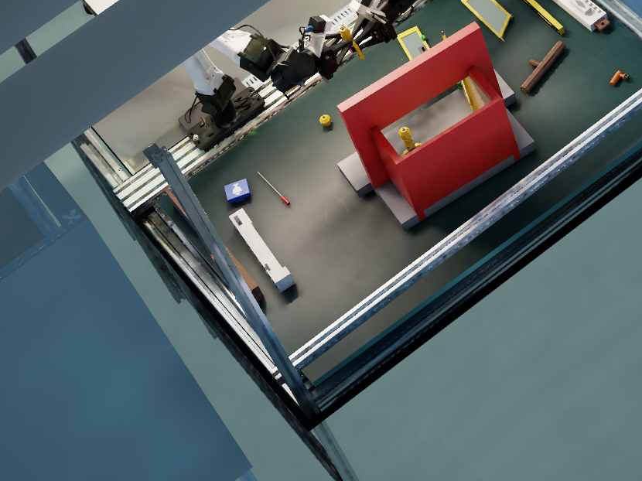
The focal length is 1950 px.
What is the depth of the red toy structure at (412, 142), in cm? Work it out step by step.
Real span ≈ 44.3 cm
Edge pixels: (348, 182), (507, 84)
Span in pixels = √((507 − 348)² + (182 − 84)²) = 187 px
Depth = focal length × real span ÷ span in pixels = 1950 × 44.3 ÷ 187 = 462.0 cm
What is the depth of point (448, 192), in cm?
447.3
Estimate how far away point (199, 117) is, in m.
4.81
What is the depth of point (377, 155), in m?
4.46
